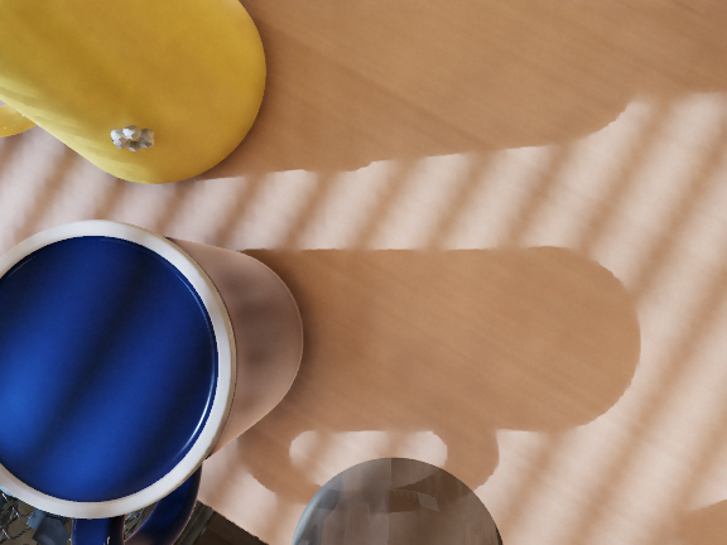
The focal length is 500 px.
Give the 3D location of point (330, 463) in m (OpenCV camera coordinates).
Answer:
(-0.015, 0.087, 0.228)

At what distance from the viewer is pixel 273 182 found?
9.33 inches

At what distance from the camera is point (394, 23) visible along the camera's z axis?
237 millimetres

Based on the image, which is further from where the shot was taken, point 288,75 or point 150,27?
point 288,75

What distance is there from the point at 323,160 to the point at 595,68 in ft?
0.430

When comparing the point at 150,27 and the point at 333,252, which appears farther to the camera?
the point at 333,252

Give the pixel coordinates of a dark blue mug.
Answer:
(52,374)

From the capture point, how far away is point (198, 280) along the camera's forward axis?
13.9 centimetres

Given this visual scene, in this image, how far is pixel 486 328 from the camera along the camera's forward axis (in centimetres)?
22.6

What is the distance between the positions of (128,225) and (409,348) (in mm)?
132

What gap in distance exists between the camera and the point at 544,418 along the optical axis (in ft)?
0.730

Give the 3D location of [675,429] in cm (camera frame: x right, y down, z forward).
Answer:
(13.6, 6.9, 21.8)

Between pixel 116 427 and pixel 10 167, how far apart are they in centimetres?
17.5

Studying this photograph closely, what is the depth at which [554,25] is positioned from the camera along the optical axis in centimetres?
23.1

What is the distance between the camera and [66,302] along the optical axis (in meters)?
0.146

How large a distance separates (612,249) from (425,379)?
0.102 meters

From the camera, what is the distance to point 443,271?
0.229 metres
